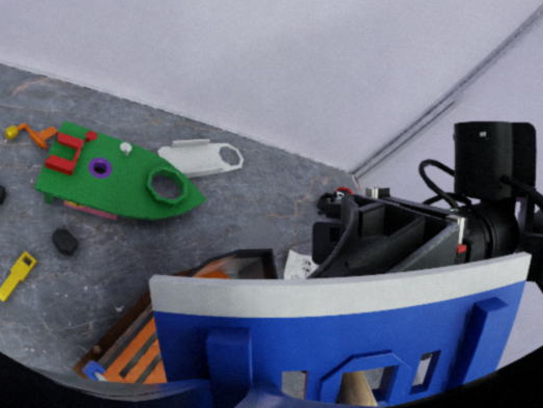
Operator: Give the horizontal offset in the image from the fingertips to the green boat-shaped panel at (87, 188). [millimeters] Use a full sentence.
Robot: To be in line with the green boat-shaped panel at (87, 188), the fingertips should slide 204 millimeters to the left.
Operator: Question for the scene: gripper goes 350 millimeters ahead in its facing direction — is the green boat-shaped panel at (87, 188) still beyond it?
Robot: nope
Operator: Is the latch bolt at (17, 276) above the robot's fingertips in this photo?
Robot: Yep.
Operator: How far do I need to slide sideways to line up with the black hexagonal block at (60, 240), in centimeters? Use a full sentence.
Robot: The left-right offset of the black hexagonal block at (60, 240) with respect to the end effector is 22.5 centimeters to the left.
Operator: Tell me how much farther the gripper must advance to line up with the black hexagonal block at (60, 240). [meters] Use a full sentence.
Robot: Only counting the approach direction, the black hexagonal block at (60, 240) is forward of the fingertip plane by 0.203 meters.
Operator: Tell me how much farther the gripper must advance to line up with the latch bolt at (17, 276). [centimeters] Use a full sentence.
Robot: Looking down the gripper's axis, the fingertips are behind the latch bolt at (17, 276) by 15.3 centimeters.
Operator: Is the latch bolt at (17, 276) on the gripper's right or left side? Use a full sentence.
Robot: Aligning the TCP with the latch bolt at (17, 276) requires a shift to the left.
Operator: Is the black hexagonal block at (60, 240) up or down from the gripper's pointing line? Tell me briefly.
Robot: It's down in the gripper's frame.
